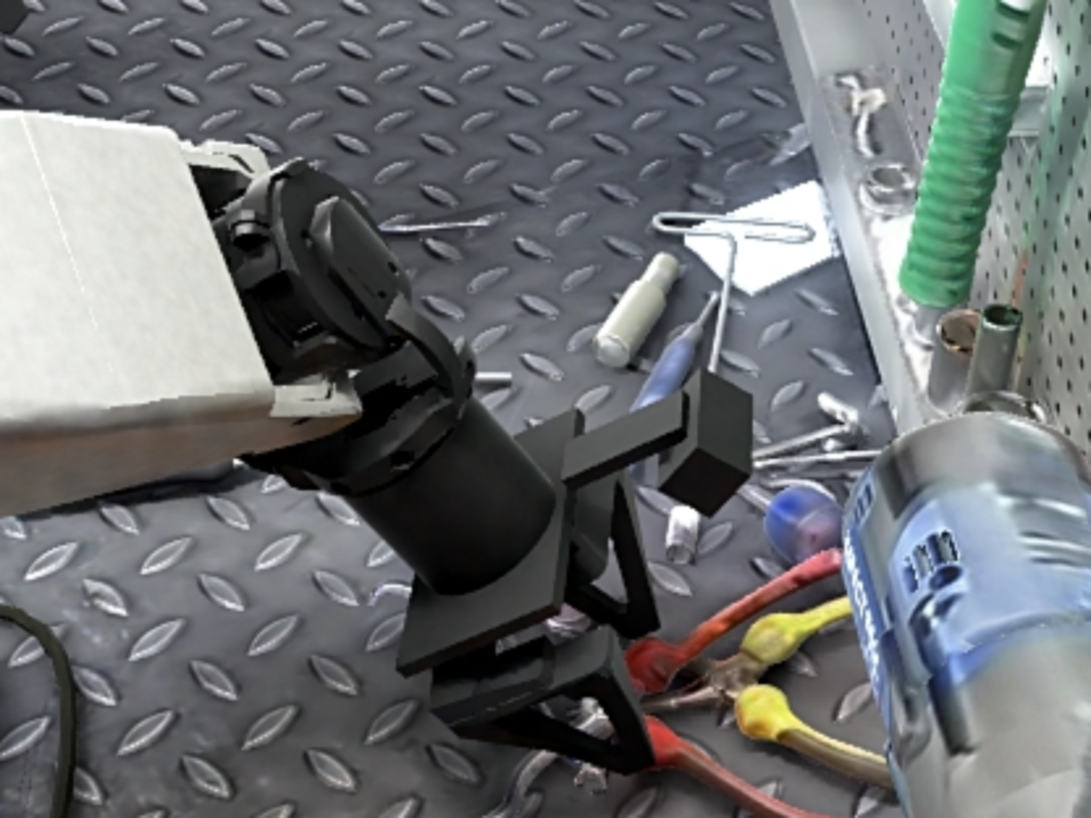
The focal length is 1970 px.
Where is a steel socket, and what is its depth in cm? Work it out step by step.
Pixel: (990, 370)
Endpoints: (986, 390), (1004, 304)
Size in the image = sqrt((1004 - 986)**2 + (390 - 304)**2) = 88 px
Actual size ~ 3.7 cm
Distance = focal length * actual size / size in the image = 1970 * 3.7 / 88 = 82.8 cm
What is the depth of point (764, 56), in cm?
115.5
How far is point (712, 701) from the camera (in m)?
0.782
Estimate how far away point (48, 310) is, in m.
0.508
